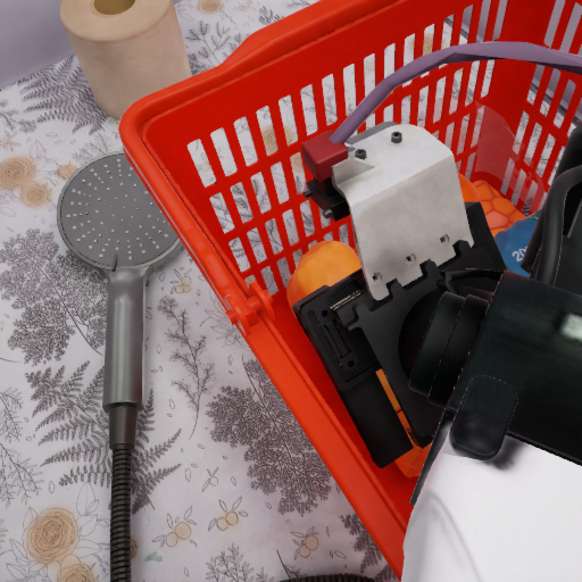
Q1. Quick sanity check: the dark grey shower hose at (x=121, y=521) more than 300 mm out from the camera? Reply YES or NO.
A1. YES

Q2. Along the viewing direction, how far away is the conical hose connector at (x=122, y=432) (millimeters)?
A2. 518

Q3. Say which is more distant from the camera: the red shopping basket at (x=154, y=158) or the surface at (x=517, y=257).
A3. surface at (x=517, y=257)

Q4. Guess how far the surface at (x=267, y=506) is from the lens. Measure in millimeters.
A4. 510

